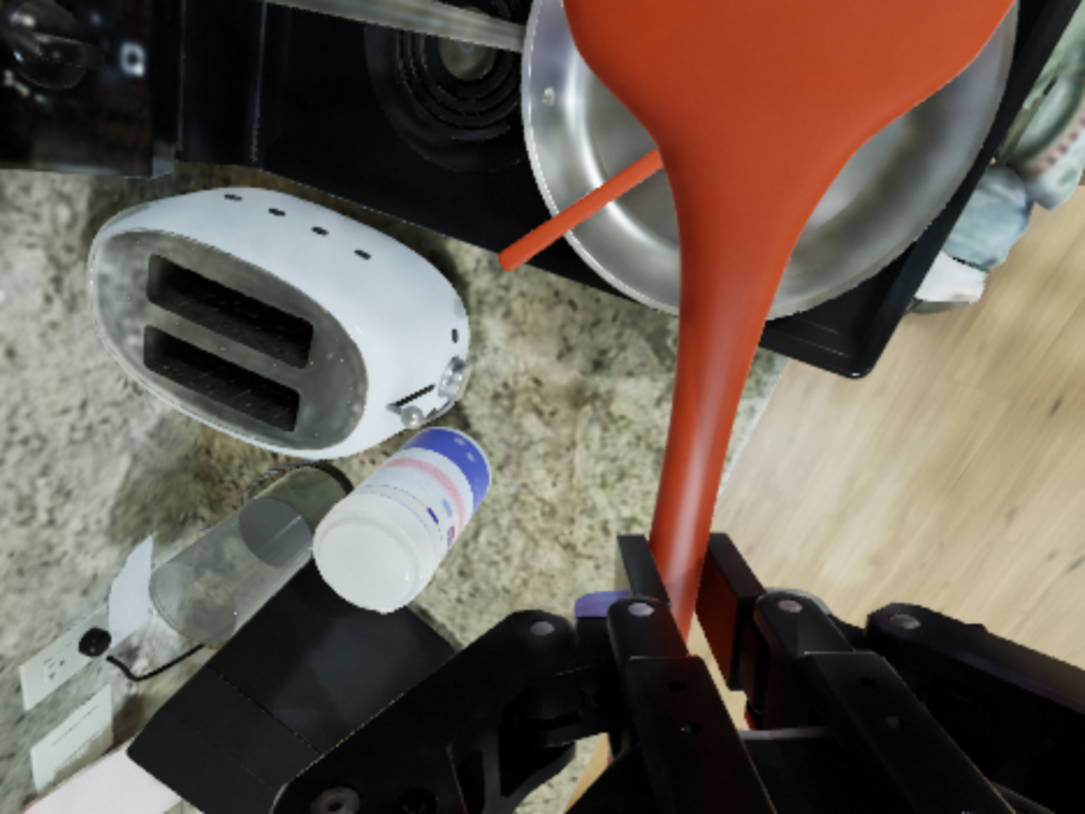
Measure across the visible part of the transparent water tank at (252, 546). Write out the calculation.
Real size ≈ 24.5 cm
Edges: (167, 625), (337, 468)
Size in pixels = √((337 − 167)² + (625 − 468)²) = 231 px
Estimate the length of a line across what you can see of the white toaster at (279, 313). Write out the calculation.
Real size ≈ 22.2 cm
Edges: (228, 433), (325, 208)
Size in pixels = √((325 − 228)² + (433 − 208)²) = 245 px
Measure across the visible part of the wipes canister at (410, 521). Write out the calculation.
Real size ≈ 10.2 cm
Edges: (366, 477), (445, 556)
Size in pixels = √((445 − 366)² + (556 − 477)²) = 112 px
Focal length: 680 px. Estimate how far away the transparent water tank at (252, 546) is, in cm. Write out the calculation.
Depth = focal length × real size ÷ size in pixels = 680 × 24.5 ÷ 231 = 72.1 cm
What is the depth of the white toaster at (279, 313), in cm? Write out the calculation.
Depth = focal length × real size ÷ size in pixels = 680 × 22.2 ÷ 245 = 61.6 cm
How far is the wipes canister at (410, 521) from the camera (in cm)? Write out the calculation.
Depth = focal length × real size ÷ size in pixels = 680 × 10.2 ÷ 112 = 61.9 cm
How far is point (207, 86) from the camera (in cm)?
52.2
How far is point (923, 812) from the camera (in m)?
0.073
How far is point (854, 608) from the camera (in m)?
1.662
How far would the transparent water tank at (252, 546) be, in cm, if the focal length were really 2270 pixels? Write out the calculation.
Depth = focal length × real size ÷ size in pixels = 2270 × 24.5 ÷ 231 = 240.8 cm
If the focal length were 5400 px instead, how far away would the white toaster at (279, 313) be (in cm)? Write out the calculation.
Depth = focal length × real size ÷ size in pixels = 5400 × 22.2 ÷ 245 = 489.3 cm
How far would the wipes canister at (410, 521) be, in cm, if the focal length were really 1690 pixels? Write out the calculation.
Depth = focal length × real size ÷ size in pixels = 1690 × 10.2 ÷ 112 = 153.9 cm
